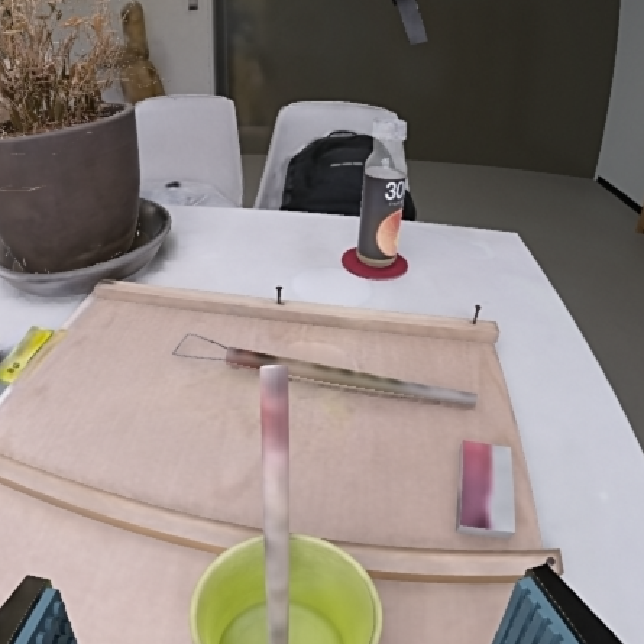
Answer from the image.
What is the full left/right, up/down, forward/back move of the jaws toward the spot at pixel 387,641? right: 67 mm, down: 159 mm, forward: 112 mm
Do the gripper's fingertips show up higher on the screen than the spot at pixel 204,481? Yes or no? no
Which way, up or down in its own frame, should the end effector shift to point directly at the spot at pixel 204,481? down
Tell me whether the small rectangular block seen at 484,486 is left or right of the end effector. right
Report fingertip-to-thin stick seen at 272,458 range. 96 mm
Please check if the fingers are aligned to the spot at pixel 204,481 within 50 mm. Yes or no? no
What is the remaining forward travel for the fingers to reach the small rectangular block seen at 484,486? 198 mm
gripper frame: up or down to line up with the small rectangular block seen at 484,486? down
